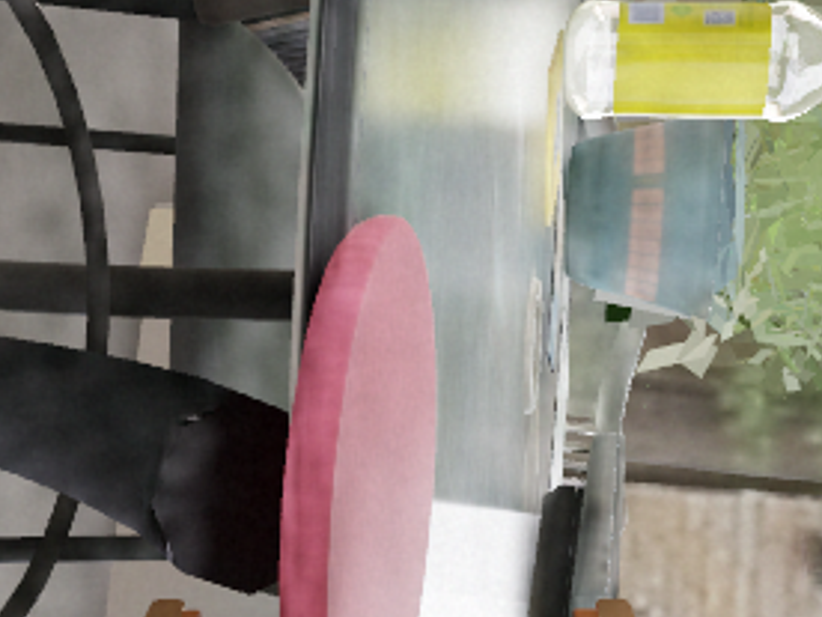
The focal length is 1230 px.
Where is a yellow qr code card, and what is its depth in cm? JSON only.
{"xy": [549, 117], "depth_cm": 57.8}
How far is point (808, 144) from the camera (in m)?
0.812
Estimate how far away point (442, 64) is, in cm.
26.4
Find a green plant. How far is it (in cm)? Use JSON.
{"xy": [710, 248], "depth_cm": 77.6}
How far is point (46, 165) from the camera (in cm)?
161.9
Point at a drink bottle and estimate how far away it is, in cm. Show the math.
Location: (638, 70)
Edges: (708, 2), (708, 119)
Size in pixels = 119 − 2 = 117 px
Physical size ≈ 6.2 cm
Distance from the camera = focal length × physical size ÷ size in pixels = 1230 × 6.2 ÷ 117 = 65.2 cm
